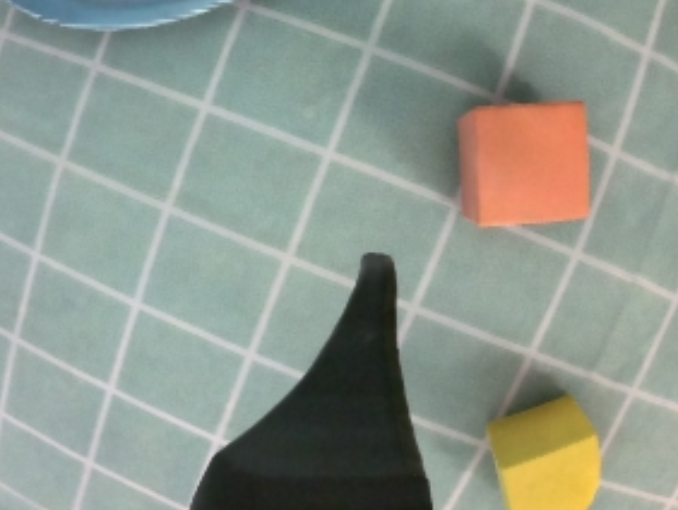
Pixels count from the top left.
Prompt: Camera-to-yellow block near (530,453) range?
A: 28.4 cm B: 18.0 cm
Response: B

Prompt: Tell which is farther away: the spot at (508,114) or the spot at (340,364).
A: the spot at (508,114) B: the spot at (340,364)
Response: A

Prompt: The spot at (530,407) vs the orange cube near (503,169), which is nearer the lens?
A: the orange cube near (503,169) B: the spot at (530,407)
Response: A

